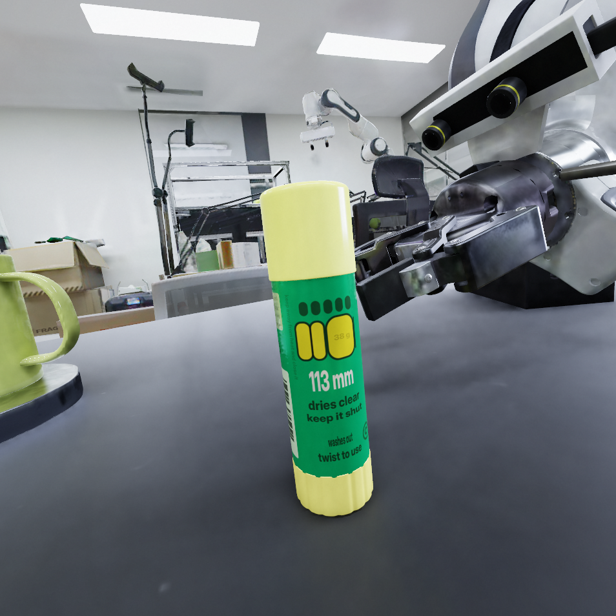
the yellow-green cup near 6,344 to the spot at pixel 482,564 straight line - 11.5 in
farther target (the yellow-green cup near 6,344, the spot at pixel 182,372) - the spot at pixel 182,372
greater camera distance (the spot at pixel 234,263, the spot at pixel 510,270) - the spot at pixel 234,263
true distance the spot at pixel 498,309 to the spot at pixel 234,263 - 53.3 in
the spot at pixel 510,270 to the spot at pixel 182,372 straight line - 10.3 in
